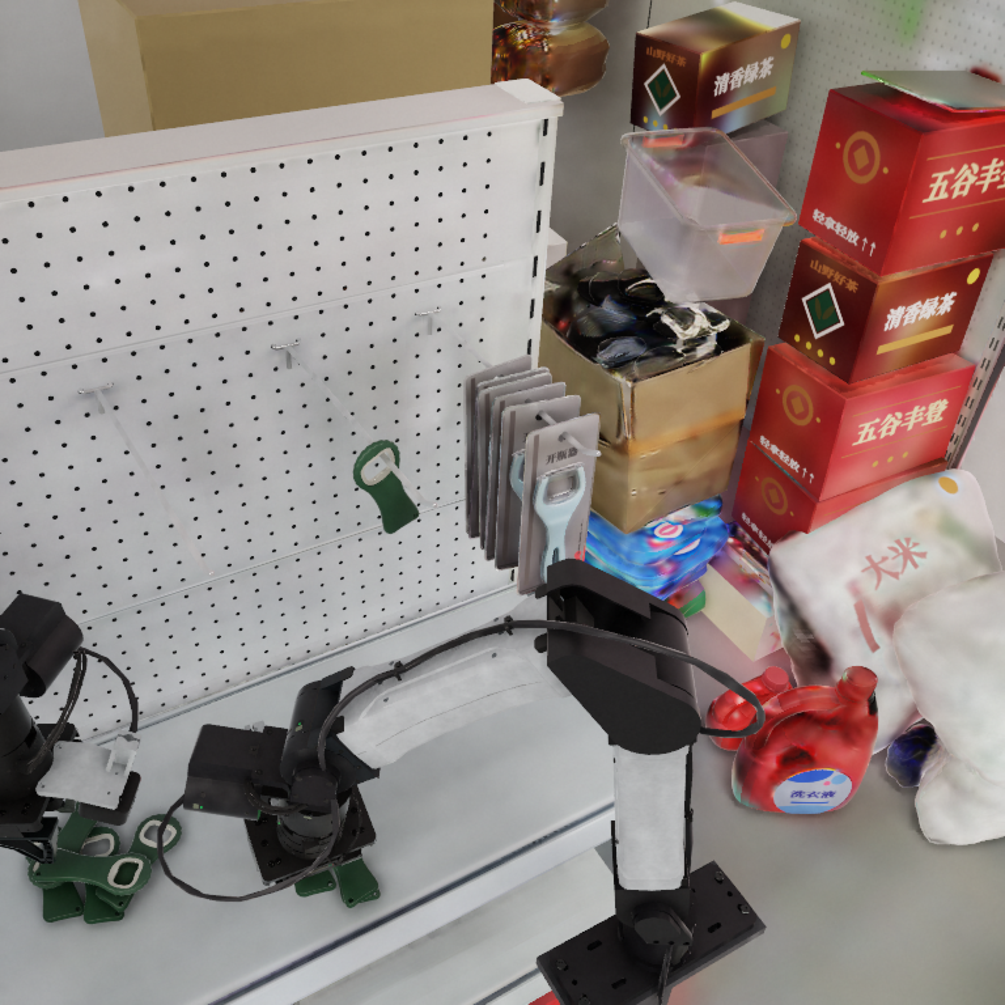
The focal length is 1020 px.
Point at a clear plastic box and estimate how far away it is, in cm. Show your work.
Pixel: (705, 236)
Edges: (623, 134), (756, 282)
Size in pixels = √((756 − 623)² + (282 − 134)²) = 199 px
True size ≈ 41.7 cm
Depth = focal length × true size / size in pixels = 1020 × 41.7 / 199 = 213.7 cm
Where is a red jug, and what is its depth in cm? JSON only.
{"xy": [826, 753], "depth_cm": 200.3}
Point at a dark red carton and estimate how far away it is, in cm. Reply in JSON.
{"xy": [686, 76], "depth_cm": 219.3}
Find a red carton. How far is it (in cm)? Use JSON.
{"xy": [784, 509], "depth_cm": 234.8}
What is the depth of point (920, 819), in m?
2.09
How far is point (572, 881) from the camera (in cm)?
134.8
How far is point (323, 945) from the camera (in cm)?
96.0
